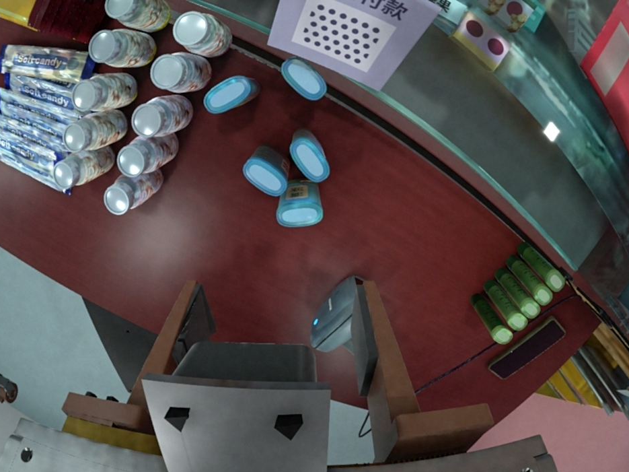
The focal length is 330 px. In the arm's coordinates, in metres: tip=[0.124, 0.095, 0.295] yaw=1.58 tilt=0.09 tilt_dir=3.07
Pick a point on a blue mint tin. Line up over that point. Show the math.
Blue mint tin: at (223, 94)
Where the gripper would land: (293, 167)
Gap right in the image ≈ -0.052 m
Gap up in the image ≈ 0.080 m
Image right, in the arm's axes = (cos(yaw), sin(yaw)) = (cos(1.58), sin(1.58)) = (-0.009, 1.000)
Image up, in the arm's axes = (-sin(yaw), cos(yaw)) = (-1.000, -0.009)
Move = gap right × image right + gap up × image up = -0.052 × (-0.009, 1.000) + 0.080 × (-1.000, -0.009) = (-0.080, -0.053) m
Target = tip + move = (0.124, 0.095) + (-0.080, -0.053) = (0.044, 0.042) m
Length of the move = √((-0.080)² + (-0.053)²) = 0.096 m
Lined up already (within 0.02 m)? 0.096 ≥ 0.02, so no
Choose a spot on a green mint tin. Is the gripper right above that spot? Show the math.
Green mint tin: at (541, 293)
Where the gripper would land: (293, 167)
Gap right in the image ≈ 0.300 m
Gap up in the image ≈ -0.118 m
Image right, in the arm's axes = (cos(yaw), sin(yaw)) = (cos(1.58), sin(1.58)) = (-0.009, 1.000)
Image up, in the arm's axes = (-sin(yaw), cos(yaw)) = (-1.000, -0.009)
Move = gap right × image right + gap up × image up = 0.300 × (-0.009, 1.000) + (-0.118) × (-1.000, -0.009) = (0.115, 0.301) m
Target = tip + move = (0.124, 0.095) + (0.115, 0.301) = (0.239, 0.396) m
Length of the move = √(0.115² + 0.301²) = 0.322 m
Lined up (within 0.02 m)? 0.322 ≥ 0.02, so no
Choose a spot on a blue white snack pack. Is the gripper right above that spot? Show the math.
Blue white snack pack: at (2, 137)
Where the gripper would land: (293, 167)
Gap right in the image ≈ -0.379 m
Gap up in the image ≈ 0.084 m
Image right, in the arm's axes = (cos(yaw), sin(yaw)) = (cos(1.58), sin(1.58)) = (-0.009, 1.000)
Image up, in the arm's axes = (-sin(yaw), cos(yaw)) = (-1.000, -0.009)
Move = gap right × image right + gap up × image up = -0.379 × (-0.009, 1.000) + 0.084 × (-1.000, -0.009) = (-0.081, -0.380) m
Target = tip + move = (0.124, 0.095) + (-0.081, -0.380) = (0.043, -0.285) m
Length of the move = √((-0.081)² + (-0.380)²) = 0.389 m
Lined up (within 0.02 m)? 0.389 ≥ 0.02, so no
